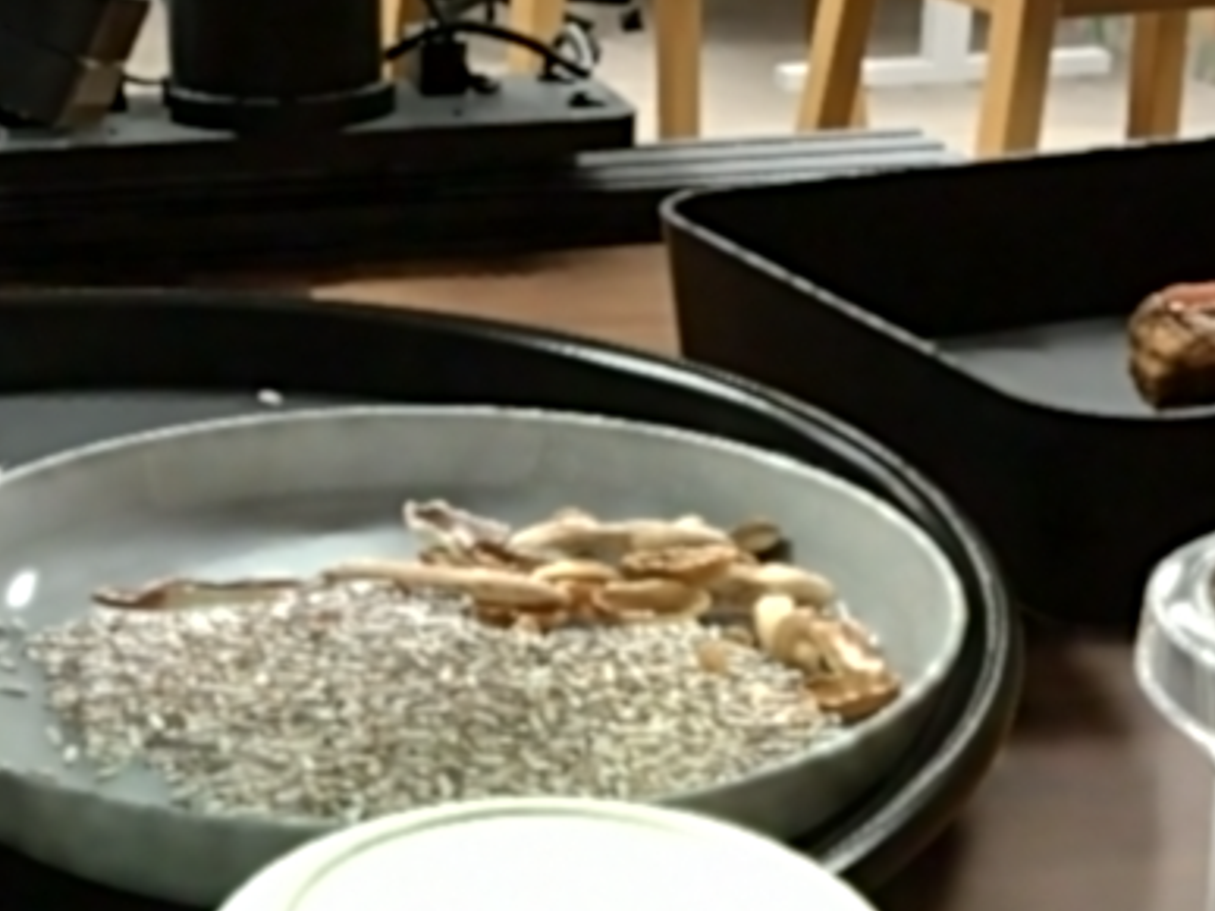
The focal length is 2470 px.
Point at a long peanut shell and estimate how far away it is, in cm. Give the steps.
Pixel: (491, 589)
Edge pixels: (330, 567), (567, 593)
Size in pixels = √((567 - 330)² + (593 - 567)²) = 238 px
Actual size ≈ 4.4 cm
Depth = focal length × actual size / size in pixels = 2470 × 4.4 / 238 = 45.7 cm
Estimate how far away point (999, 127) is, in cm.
167.4
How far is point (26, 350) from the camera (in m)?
0.59
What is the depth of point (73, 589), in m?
0.46
